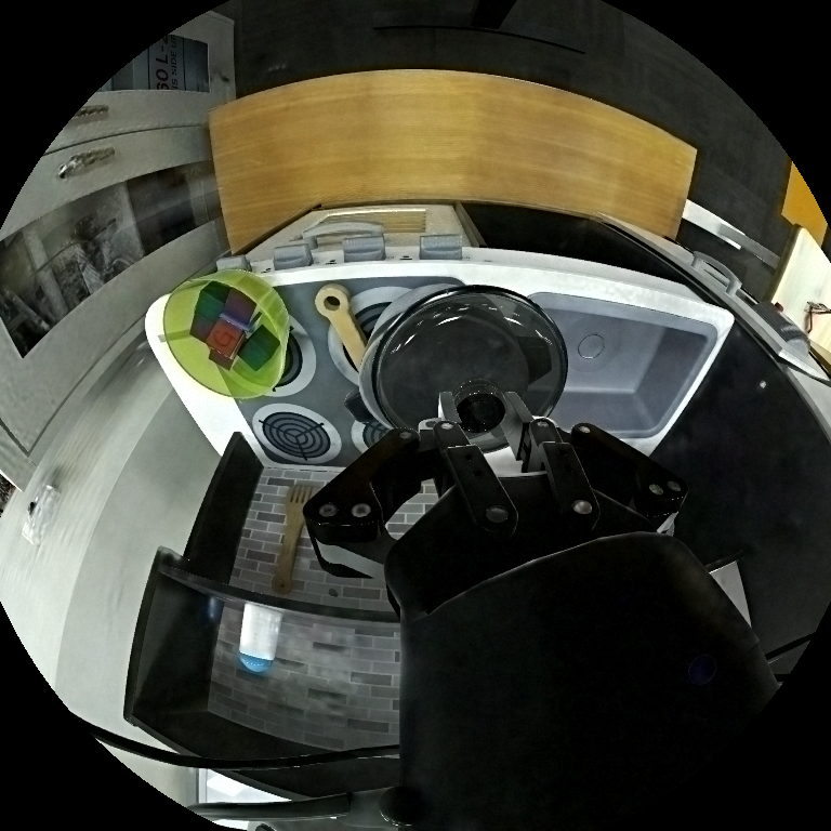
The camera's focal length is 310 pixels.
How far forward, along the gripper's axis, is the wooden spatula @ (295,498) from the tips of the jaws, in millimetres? 140 mm.
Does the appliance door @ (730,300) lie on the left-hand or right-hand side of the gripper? Right.
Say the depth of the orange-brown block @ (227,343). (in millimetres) 215 mm.
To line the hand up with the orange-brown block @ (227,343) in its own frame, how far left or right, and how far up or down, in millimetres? Left by 185 mm; up by 30 mm.
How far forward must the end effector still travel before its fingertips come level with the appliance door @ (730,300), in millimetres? 92 mm.
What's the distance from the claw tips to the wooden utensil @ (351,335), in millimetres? 131 mm.
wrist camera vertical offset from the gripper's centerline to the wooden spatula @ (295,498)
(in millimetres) Down by 195 mm.
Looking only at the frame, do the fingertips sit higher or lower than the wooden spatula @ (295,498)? Higher.
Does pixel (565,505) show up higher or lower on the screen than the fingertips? Lower.
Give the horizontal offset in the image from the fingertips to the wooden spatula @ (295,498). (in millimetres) Left by 193 mm.
